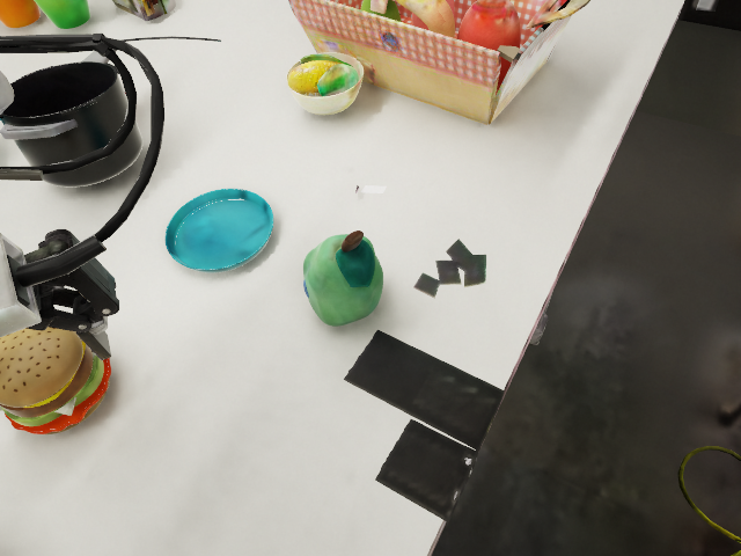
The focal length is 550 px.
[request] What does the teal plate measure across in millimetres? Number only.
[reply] 97
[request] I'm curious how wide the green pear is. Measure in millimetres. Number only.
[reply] 61
